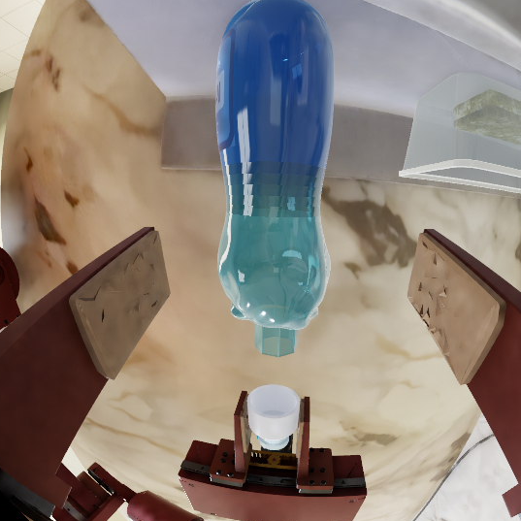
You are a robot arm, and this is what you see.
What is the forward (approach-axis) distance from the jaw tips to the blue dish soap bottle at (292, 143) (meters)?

~0.036 meters

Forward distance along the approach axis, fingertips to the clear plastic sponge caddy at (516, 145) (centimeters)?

~7.9 centimeters

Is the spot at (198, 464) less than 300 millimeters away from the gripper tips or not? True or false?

True

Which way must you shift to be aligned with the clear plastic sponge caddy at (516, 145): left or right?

Right

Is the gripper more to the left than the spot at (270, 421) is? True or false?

False

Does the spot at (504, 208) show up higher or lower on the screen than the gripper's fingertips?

Higher

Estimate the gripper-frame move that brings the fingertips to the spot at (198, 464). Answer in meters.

0.072 meters left, 0.179 meters down and 0.006 meters forward

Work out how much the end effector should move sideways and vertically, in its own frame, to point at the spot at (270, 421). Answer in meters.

0.012 meters left and 0.103 meters down

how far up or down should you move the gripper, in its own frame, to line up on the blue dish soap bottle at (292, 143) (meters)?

0.034 meters up

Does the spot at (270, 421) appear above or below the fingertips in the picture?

Below

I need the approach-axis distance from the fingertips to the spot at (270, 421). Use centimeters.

~1.1 centimeters

